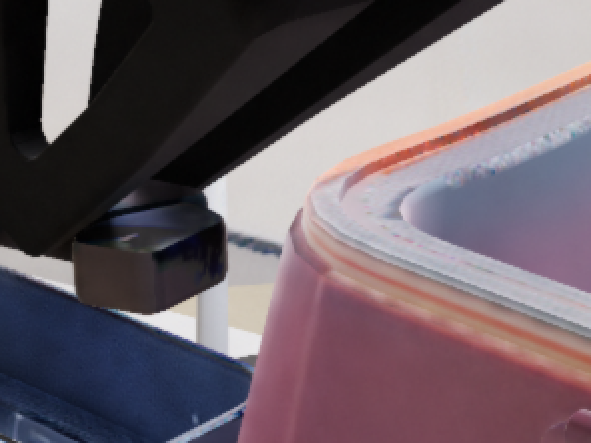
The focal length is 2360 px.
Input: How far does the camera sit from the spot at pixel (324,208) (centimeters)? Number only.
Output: 40.8
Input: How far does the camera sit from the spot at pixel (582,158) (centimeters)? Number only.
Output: 47.0
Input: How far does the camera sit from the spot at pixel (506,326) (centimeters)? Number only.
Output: 36.8
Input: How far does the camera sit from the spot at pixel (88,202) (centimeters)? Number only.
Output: 29.7
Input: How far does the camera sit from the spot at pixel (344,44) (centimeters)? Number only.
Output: 29.7
